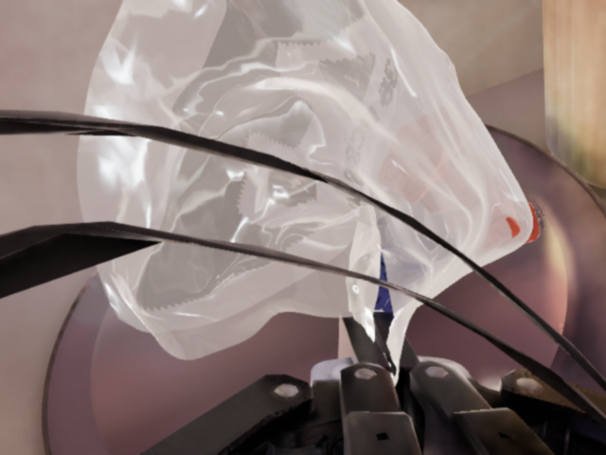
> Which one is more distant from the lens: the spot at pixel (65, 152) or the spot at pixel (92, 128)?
Looks like the spot at pixel (65, 152).
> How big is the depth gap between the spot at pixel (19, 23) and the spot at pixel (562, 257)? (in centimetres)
Approximately 9 centimeters.
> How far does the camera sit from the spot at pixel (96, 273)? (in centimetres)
Depth: 36 centimeters.
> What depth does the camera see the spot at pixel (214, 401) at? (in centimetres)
Approximately 26 centimeters.
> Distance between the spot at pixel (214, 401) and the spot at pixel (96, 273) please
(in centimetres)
15 centimeters or so.
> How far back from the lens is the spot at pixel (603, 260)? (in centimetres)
About 25 centimeters.
